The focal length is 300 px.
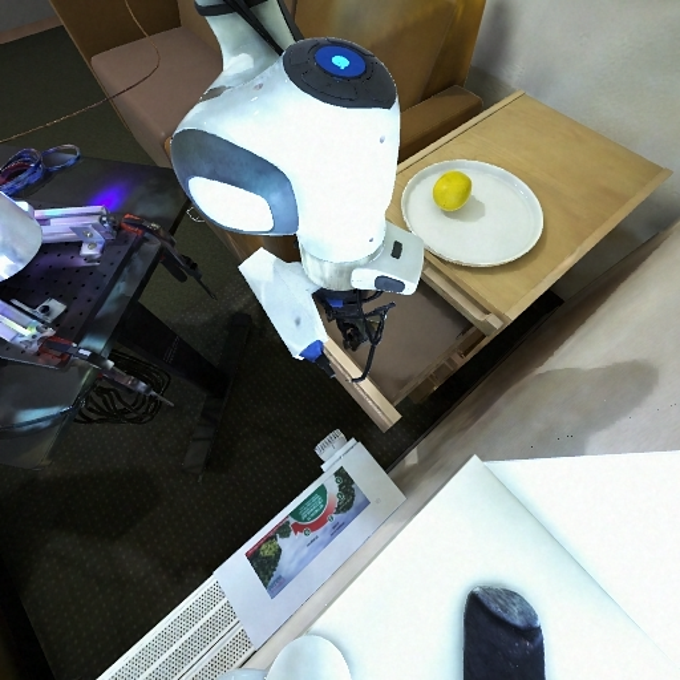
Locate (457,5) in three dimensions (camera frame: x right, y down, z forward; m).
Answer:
(0.268, -0.760, 0.687)

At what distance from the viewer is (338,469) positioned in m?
0.524

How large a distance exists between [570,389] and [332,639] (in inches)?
14.72

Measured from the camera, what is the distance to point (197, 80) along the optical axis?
1259mm

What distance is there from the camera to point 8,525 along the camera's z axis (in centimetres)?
100.9

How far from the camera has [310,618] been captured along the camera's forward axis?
1.248ft

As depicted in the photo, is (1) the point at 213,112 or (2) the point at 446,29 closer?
(1) the point at 213,112

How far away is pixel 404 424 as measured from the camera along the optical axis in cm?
113.1

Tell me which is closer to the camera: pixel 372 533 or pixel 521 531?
pixel 521 531

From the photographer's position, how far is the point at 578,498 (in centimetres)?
25.9

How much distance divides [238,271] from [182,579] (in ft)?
3.903

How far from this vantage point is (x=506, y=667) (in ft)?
0.908

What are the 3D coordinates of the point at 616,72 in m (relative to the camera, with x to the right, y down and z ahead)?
(0.681, -0.658, 0.742)

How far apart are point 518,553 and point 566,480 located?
146 mm

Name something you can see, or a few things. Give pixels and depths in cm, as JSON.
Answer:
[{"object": "yellow fruit", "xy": [452, 197], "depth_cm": 54.5}]

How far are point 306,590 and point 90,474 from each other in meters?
1.037

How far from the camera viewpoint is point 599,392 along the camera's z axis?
0.288 meters

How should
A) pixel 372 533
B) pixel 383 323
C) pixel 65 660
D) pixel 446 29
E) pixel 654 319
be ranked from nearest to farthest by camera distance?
pixel 383 323 → pixel 654 319 → pixel 372 533 → pixel 446 29 → pixel 65 660
